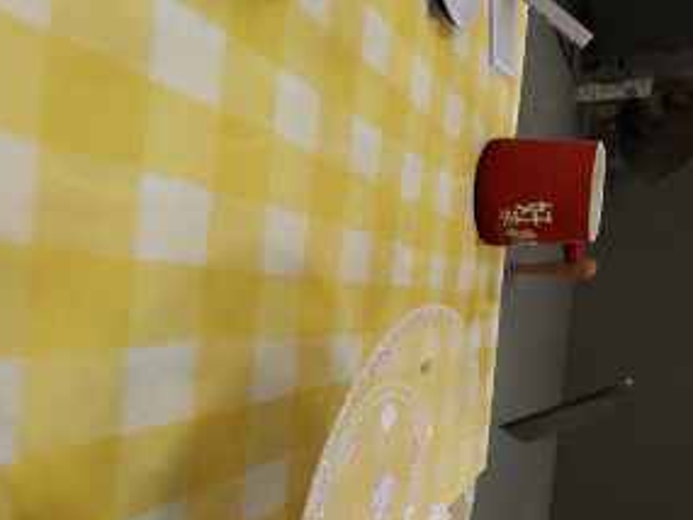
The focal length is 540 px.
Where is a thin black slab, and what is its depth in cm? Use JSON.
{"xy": [570, 411], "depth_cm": 38.3}
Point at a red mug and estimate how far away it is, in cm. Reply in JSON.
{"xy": [548, 195], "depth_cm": 39.9}
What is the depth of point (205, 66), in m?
0.177
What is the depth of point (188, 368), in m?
0.182
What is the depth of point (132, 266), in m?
0.159
